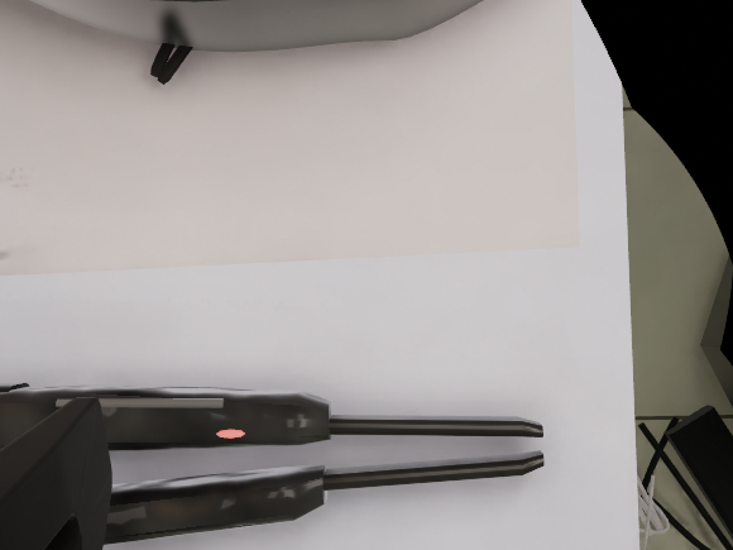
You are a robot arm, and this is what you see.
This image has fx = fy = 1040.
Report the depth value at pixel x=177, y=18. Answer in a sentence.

I'd say 273 mm.

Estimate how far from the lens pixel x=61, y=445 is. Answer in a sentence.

Pixel x=61, y=445 sits about 110 mm away.

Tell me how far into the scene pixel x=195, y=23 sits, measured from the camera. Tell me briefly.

Approximately 277 mm.

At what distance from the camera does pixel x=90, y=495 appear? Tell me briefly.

Close to 122 mm.

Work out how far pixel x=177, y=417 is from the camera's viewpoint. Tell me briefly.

Maybe 279 mm.

